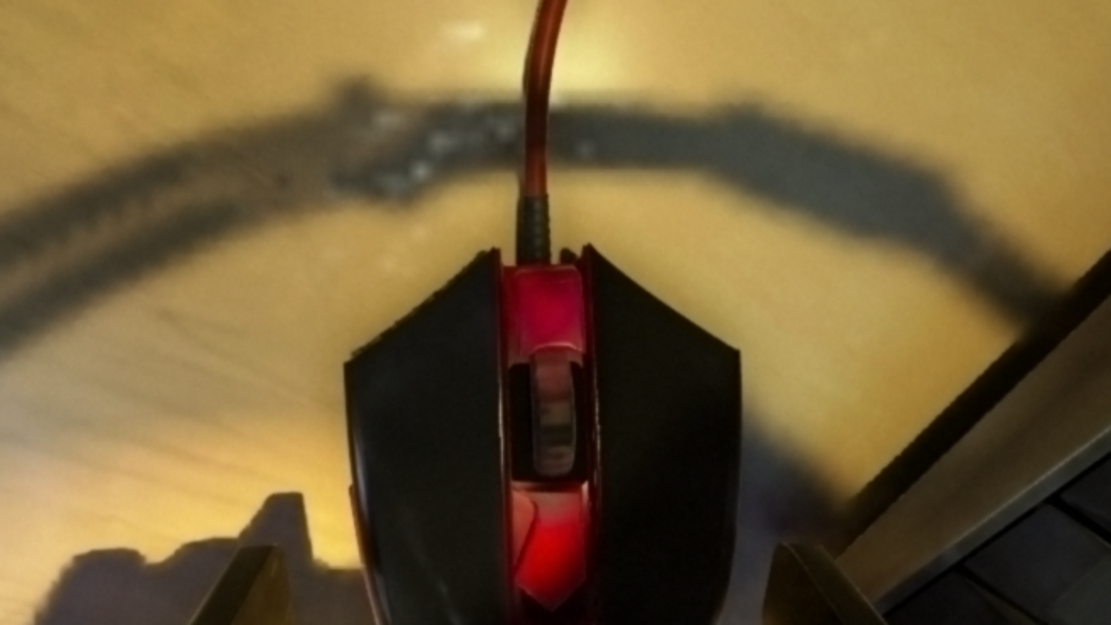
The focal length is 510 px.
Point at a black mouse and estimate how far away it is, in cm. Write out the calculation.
Pixel: (576, 563)
Edges: (350, 501), (741, 481)
Size in the image = √((741 - 350)² + (501 - 481)²) = 392 px
True size ≈ 6.4 cm
Distance = focal length · true size / size in the image = 510 · 6.4 / 392 = 8.3 cm
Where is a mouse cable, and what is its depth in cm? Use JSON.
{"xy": [536, 122], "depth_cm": 8.0}
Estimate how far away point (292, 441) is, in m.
0.109
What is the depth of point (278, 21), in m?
0.083
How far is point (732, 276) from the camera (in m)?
0.097
